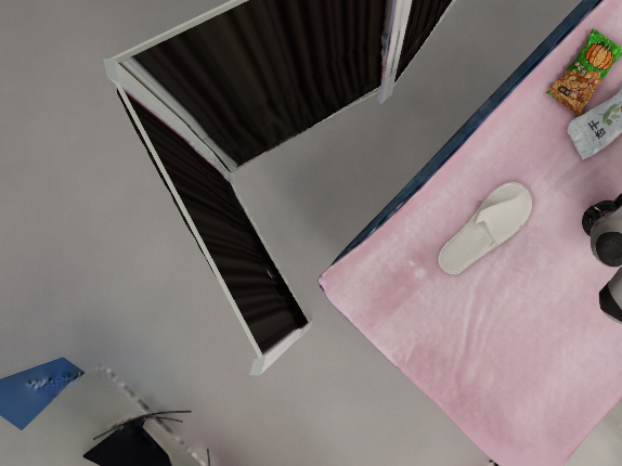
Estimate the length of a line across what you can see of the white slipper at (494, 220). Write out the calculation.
Physical span ~ 27.8 cm
Endpoints: (445, 270), (527, 188)
Apparent span = sqrt((527 - 445)**2 + (270 - 188)**2) = 116 px
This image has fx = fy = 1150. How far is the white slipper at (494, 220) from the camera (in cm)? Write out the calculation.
Depth = focal length * physical span / apparent span = 1150 * 27.8 / 116 = 275.6 cm
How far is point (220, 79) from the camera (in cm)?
226.9
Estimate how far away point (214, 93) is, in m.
2.359
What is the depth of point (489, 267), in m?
2.756
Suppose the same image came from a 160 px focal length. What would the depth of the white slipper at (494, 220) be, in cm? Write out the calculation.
Depth = focal length * physical span / apparent span = 160 * 27.8 / 116 = 38.3 cm
